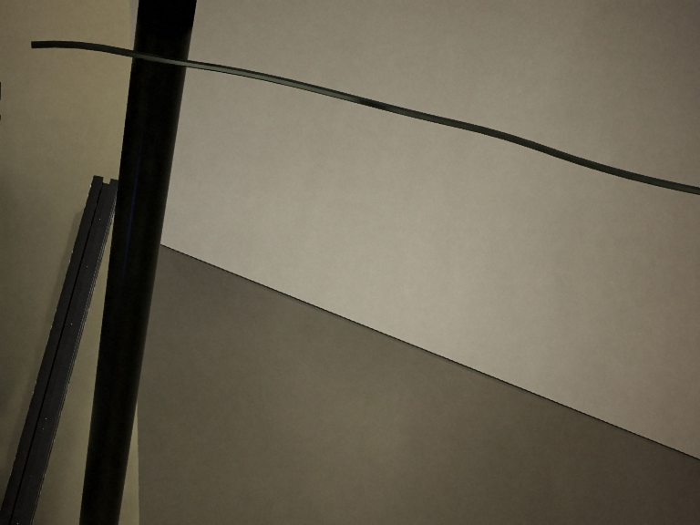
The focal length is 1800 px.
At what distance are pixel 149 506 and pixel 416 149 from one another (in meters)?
0.81

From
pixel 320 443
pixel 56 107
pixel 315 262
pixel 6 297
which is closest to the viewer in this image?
pixel 6 297

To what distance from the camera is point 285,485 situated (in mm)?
2526

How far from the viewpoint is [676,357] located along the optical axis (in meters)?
2.79

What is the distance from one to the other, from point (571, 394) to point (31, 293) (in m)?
1.30

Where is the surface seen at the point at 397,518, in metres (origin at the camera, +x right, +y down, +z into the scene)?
(0.067, 0.360, 2.525)

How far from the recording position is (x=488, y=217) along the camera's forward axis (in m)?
2.89

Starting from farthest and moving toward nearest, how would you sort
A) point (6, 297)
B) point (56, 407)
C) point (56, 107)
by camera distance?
point (56, 107) → point (6, 297) → point (56, 407)

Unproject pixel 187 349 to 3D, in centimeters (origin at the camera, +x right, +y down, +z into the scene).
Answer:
(-23.9, 12.8, 263.6)

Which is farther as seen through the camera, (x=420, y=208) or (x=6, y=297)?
(x=420, y=208)

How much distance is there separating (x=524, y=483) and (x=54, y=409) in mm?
1248

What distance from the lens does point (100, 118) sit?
1.71 meters

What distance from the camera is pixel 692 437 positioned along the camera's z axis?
2700 millimetres

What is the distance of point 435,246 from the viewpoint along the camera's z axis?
2.84m

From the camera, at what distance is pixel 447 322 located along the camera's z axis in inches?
108.27

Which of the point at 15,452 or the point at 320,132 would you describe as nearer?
the point at 15,452

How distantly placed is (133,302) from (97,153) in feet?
1.90

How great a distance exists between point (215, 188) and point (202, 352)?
31.5cm

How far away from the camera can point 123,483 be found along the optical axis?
1326 mm

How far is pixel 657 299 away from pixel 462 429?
431 millimetres

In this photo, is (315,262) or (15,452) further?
(315,262)

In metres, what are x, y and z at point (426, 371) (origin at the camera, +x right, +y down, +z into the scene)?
(0.114, 0.163, 2.687)

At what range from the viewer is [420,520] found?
8.297ft
